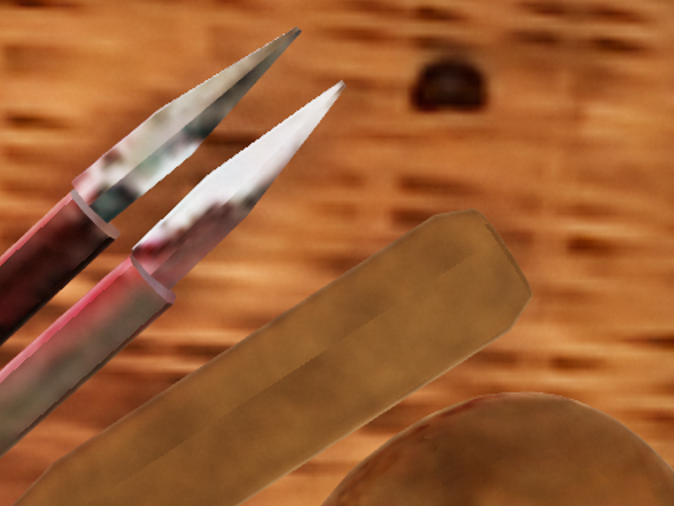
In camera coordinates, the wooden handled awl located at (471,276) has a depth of eight inches.
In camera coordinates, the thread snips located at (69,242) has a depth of eight inches.
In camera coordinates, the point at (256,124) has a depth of eight inches.
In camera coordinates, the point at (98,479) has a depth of eight inches.
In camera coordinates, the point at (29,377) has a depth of eight inches.
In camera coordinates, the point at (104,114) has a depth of eight inches.
